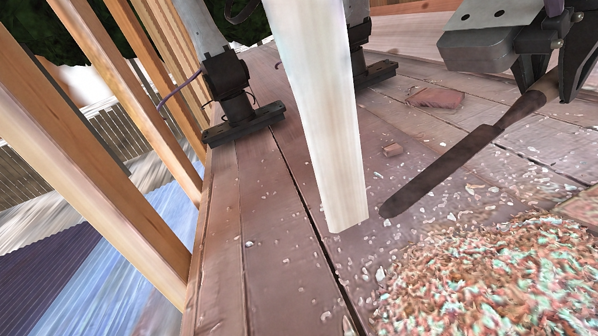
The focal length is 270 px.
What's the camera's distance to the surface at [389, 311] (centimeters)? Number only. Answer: 21.9
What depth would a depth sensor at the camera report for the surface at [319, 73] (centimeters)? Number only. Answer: 17.9
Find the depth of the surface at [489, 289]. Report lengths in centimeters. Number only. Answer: 19.7
